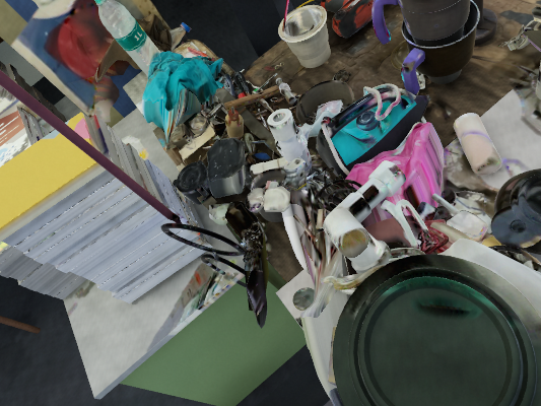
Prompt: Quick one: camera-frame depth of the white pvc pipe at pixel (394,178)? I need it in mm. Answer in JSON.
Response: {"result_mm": 713}

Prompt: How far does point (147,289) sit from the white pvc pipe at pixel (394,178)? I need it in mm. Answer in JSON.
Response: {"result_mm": 643}

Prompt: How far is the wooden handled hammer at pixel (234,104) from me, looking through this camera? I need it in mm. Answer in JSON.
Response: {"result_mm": 1059}

